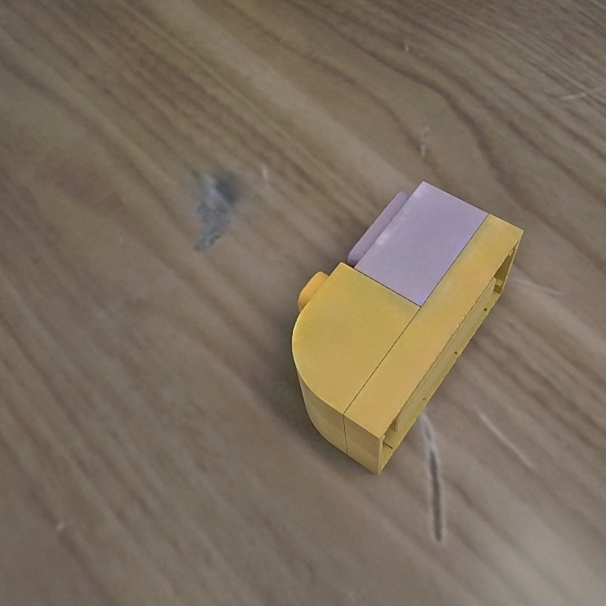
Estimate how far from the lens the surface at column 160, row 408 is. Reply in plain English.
Roughly 7.4 in.

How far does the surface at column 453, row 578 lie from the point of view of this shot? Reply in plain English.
Close to 6.3 in.

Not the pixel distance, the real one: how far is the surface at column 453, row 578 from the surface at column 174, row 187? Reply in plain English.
Somewhere around 5.7 in.

